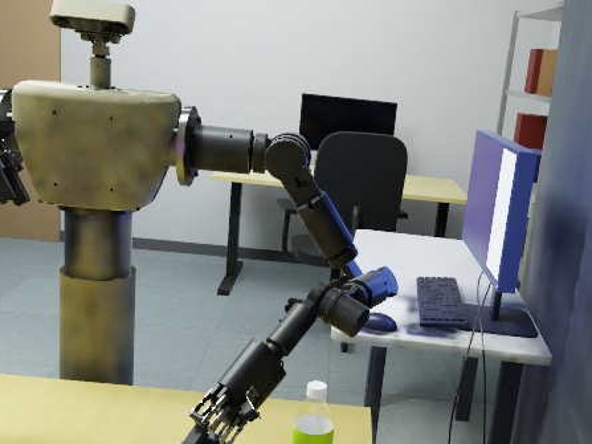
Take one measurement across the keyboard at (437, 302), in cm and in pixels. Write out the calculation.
Physical size ≈ 12.4 cm
Opposite edges: (418, 302), (461, 302)
Size in the image = 461 − 418 = 43 px
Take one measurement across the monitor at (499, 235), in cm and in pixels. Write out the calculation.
Physical size ≈ 53.9 cm
Opposite edges: (498, 135), (500, 335)
Size in the image = √((500 − 498)² + (335 − 135)²) = 200 px
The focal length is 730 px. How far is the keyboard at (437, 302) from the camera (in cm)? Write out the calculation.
Depth = focal length × physical size / size in the image = 730 × 12.4 / 43 = 210.5 cm
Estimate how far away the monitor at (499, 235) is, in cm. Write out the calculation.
Depth = focal length × physical size / size in the image = 730 × 53.9 / 200 = 196.7 cm
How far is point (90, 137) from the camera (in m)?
1.408
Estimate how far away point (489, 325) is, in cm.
200.5
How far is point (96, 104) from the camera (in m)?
1.393
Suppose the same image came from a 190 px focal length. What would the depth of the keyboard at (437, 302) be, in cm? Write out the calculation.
Depth = focal length × physical size / size in the image = 190 × 12.4 / 43 = 54.8 cm
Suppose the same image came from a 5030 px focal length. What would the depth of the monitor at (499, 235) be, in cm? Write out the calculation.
Depth = focal length × physical size / size in the image = 5030 × 53.9 / 200 = 1355.6 cm
